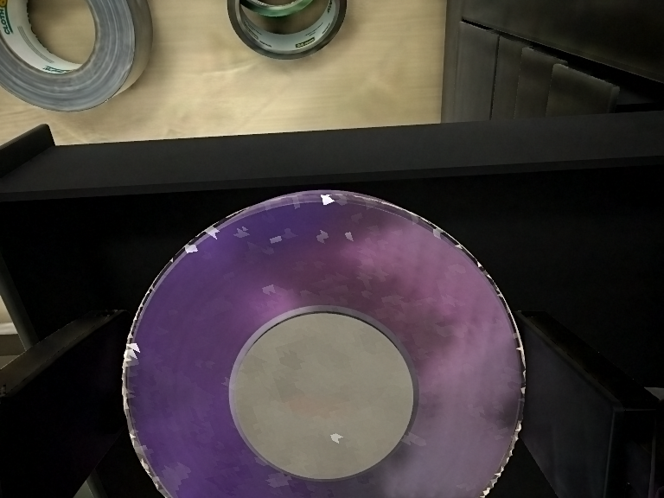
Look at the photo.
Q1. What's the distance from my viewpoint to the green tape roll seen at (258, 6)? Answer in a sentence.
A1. It's 0.412 meters away.

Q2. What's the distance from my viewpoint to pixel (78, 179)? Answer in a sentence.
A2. It's 0.135 meters away.

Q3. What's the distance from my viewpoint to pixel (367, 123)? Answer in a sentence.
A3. It's 0.486 meters away.

